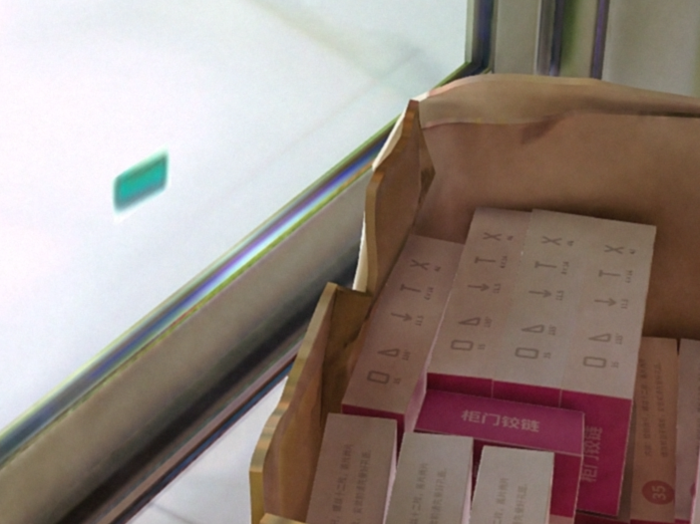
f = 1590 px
Which has the lower depth value, the spot at (454, 104) or the spot at (323, 474)?

the spot at (323, 474)

Would the spot at (506, 184) be more than 70 inches from the camera in this shot?

no

Tell me how far it is between the spot at (506, 184) and the spot at (323, 474).

7.6 inches

What's the camera depth reading for the spot at (312, 364)?

24.9 inches

Of the two, the spot at (154, 357) and the spot at (286, 458), which is closest to the camera?

the spot at (286, 458)

Estimate the camera's range to the spot at (663, 392).

28.7 inches

